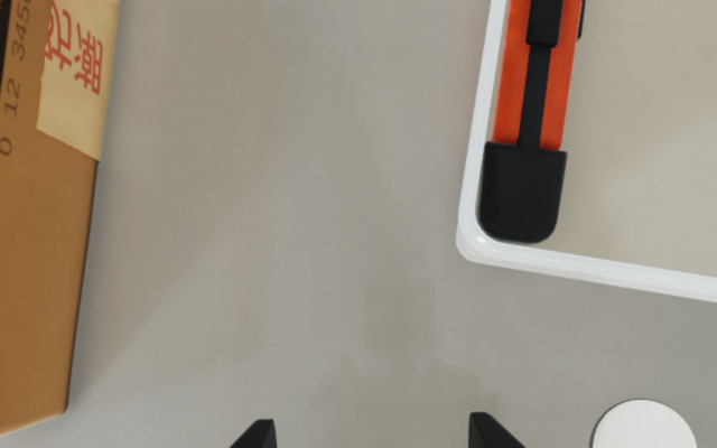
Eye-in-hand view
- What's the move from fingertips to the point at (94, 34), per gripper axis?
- left: 7.9 centimetres, up: 5.3 centimetres, forward: 11.1 centimetres
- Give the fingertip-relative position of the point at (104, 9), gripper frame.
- left: 7.8 centimetres, up: 5.9 centimetres, forward: 12.0 centimetres
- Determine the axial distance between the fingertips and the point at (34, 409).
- ~5.1 centimetres
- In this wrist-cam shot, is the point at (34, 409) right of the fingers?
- no
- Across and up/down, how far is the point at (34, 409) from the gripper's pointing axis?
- left: 8.7 centimetres, down: 3.4 centimetres
